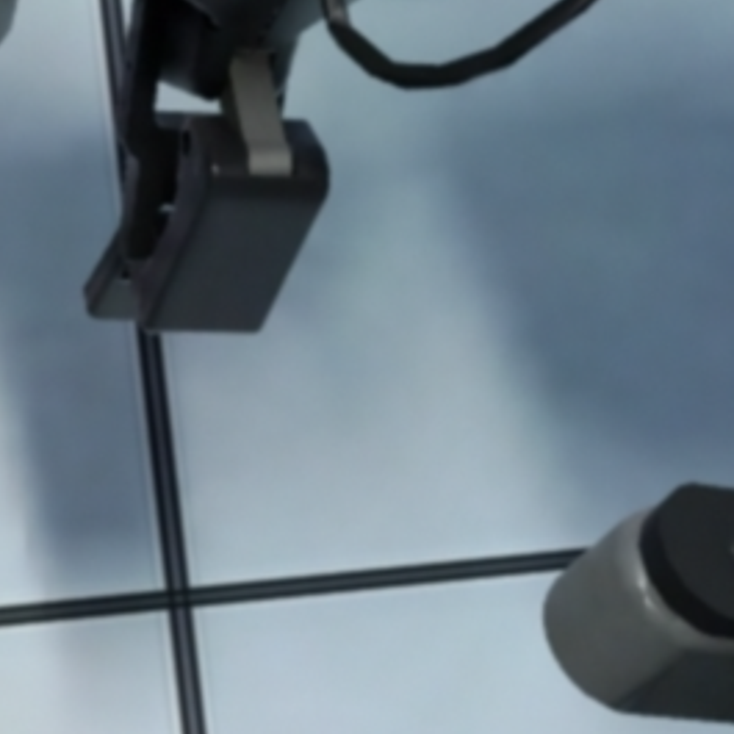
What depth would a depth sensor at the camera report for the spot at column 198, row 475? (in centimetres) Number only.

108.8

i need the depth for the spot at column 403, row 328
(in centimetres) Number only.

111.0

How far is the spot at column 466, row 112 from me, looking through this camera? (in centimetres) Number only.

113.9

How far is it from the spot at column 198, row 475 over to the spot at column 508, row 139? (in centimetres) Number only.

13.4

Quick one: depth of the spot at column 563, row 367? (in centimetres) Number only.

110.8

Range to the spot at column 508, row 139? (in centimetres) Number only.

113.6

